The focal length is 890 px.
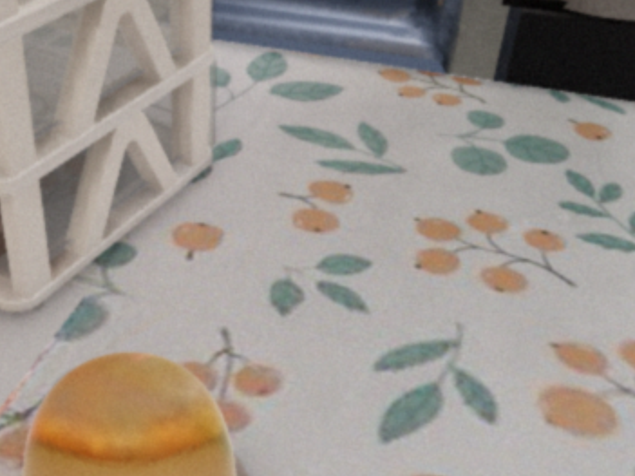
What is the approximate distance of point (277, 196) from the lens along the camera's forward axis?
0.468m

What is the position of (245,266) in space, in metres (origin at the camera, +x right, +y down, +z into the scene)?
(-0.034, 0.014, 0.417)

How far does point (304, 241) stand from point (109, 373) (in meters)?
0.181

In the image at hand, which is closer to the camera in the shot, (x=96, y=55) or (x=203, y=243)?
(x=96, y=55)

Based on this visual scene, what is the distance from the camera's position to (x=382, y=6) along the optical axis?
782 mm

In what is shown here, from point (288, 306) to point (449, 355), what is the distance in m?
0.073

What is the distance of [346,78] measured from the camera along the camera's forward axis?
1.914ft

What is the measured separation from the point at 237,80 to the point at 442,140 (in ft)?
0.453

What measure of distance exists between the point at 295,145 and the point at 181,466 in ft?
0.924

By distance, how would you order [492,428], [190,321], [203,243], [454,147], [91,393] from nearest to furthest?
[91,393] → [492,428] → [190,321] → [203,243] → [454,147]

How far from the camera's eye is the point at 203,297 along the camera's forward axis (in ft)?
1.299

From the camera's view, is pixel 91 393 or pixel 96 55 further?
pixel 96 55

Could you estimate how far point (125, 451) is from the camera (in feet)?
0.829

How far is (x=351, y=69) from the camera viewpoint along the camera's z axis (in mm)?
595

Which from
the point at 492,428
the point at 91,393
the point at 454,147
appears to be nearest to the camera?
the point at 91,393

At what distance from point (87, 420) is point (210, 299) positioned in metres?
0.142

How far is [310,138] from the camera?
52.0 cm

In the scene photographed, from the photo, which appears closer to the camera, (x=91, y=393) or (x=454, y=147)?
(x=91, y=393)

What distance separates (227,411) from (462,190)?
0.206 meters

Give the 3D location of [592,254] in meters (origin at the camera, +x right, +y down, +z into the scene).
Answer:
(0.135, 0.008, 0.449)

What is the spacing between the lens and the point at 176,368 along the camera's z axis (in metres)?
0.281

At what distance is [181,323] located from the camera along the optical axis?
381 millimetres

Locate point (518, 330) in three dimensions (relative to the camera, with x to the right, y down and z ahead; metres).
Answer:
(0.088, 0.041, 0.397)
